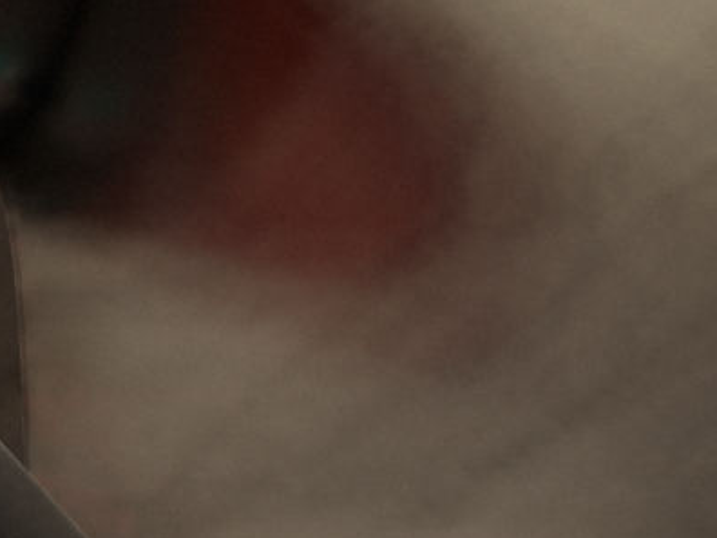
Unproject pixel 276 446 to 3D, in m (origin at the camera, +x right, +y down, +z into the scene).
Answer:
(-0.018, 0.039, 0.322)

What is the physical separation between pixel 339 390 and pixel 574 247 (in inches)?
2.59

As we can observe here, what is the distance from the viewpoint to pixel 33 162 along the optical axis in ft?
1.490

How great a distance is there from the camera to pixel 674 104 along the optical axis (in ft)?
0.864

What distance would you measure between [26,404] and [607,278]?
206mm

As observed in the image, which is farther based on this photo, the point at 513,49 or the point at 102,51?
the point at 102,51

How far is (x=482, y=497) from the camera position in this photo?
27.1cm

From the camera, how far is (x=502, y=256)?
0.285m

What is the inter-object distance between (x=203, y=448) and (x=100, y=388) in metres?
0.054

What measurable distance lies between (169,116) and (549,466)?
0.179 m

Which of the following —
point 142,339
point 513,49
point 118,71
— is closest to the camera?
point 513,49

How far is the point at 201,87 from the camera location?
39.0 centimetres

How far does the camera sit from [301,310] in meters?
0.329

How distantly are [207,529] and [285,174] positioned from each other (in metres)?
0.084

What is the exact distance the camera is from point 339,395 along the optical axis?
0.310 meters

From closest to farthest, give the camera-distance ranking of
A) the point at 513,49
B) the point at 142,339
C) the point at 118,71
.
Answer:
the point at 513,49 < the point at 142,339 < the point at 118,71

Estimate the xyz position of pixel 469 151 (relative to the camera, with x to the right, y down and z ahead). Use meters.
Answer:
(0.023, -0.024, 0.301)

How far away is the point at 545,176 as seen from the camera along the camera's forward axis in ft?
0.927

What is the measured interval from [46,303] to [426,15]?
6.17 inches

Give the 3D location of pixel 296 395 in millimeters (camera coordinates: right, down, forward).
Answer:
(-14, 28, 321)

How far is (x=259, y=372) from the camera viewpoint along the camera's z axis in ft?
1.096

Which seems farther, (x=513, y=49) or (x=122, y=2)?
(x=122, y=2)
